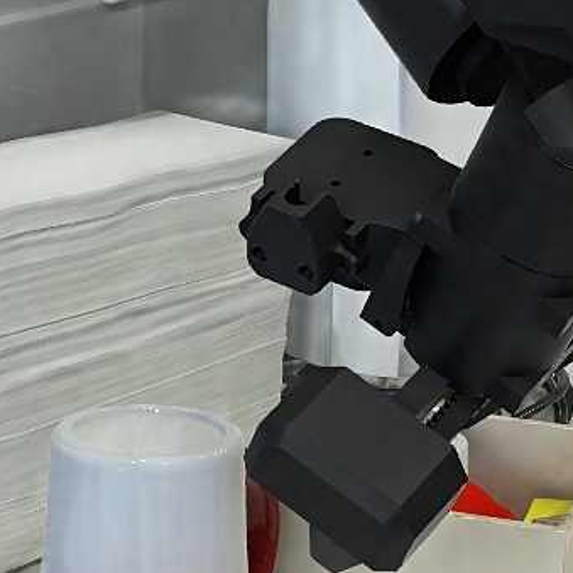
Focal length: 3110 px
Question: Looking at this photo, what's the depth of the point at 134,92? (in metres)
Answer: The camera is 1.54 m from the point at 134,92.

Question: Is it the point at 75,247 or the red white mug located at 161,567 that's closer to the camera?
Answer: That's the red white mug located at 161,567.

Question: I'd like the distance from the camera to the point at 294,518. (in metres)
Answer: Around 1.25 m.

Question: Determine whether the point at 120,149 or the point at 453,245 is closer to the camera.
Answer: The point at 453,245 is in front.

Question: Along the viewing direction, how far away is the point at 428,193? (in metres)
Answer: 1.02 m or so.

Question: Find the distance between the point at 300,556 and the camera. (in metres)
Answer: Close to 1.26 m.

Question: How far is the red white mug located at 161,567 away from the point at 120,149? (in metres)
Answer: roughly 0.29 m

